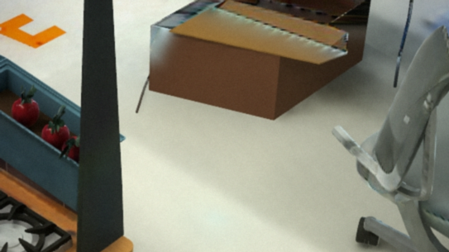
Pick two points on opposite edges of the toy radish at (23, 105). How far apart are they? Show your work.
Actual size ≈ 4.1 cm
Endpoints: (12, 105), (38, 105)
Size in the image = 38 - 12 = 26 px
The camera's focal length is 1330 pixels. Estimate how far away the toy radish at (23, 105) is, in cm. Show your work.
Depth = focal length * actual size / size in the image = 1330 * 4.1 / 26 = 209.7 cm
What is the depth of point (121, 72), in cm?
350.6
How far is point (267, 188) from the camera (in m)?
3.175
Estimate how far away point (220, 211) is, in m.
3.096
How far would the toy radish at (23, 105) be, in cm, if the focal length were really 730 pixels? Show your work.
Depth = focal length * actual size / size in the image = 730 * 4.1 / 26 = 115.1 cm
